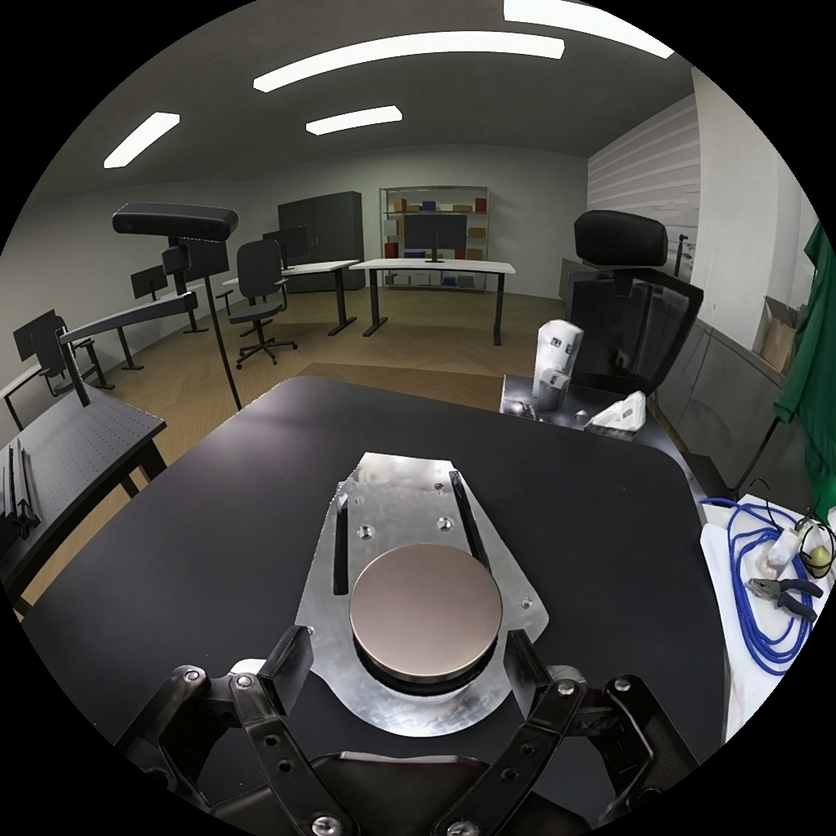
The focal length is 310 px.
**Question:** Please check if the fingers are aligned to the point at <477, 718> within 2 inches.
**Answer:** No.

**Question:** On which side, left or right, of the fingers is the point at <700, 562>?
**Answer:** right

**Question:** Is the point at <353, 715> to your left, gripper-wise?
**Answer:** Yes.

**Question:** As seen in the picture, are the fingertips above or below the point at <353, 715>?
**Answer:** Above.

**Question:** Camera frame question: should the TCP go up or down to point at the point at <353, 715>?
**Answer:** down

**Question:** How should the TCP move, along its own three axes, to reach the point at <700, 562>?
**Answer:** 12.1 inches right / 2.1 inches down / 3.5 inches forward.

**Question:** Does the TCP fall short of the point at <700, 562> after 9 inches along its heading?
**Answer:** No.

